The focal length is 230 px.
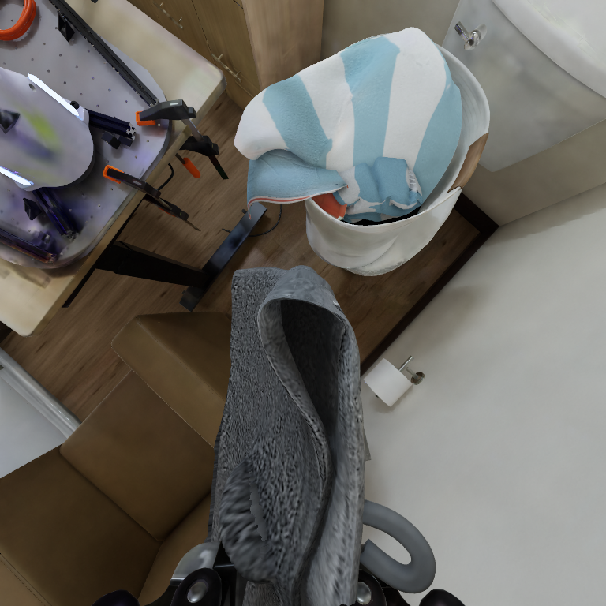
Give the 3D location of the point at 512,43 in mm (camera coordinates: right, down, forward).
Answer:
(492, -608, 548)

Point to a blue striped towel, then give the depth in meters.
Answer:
(296,132), 0.452 meters

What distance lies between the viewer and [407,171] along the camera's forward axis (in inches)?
19.83

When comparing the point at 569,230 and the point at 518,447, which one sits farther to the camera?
the point at 569,230

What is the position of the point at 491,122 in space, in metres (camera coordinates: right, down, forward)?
(0.578, -0.554, 0.717)

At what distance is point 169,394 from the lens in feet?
1.90

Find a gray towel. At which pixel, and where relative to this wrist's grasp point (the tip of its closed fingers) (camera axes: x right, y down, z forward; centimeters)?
(288,494), offset (0.1, -2.6, -2.9)

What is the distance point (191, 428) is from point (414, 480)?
2.300ft

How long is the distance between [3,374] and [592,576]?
6.989 feet

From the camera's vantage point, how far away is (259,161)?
0.49 meters

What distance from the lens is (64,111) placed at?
39.7 cm

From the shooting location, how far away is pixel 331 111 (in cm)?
47.8

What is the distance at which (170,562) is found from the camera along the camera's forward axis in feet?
2.22

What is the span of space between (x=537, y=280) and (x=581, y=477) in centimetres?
55.0

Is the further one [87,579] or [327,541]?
[87,579]

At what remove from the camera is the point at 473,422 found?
511mm

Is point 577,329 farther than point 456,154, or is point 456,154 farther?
point 456,154

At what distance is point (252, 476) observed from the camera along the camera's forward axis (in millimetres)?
88

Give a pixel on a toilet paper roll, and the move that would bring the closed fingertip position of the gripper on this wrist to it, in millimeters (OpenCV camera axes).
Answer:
(379,382), offset (250, 165, 643)

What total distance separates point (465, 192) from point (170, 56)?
127.3 cm
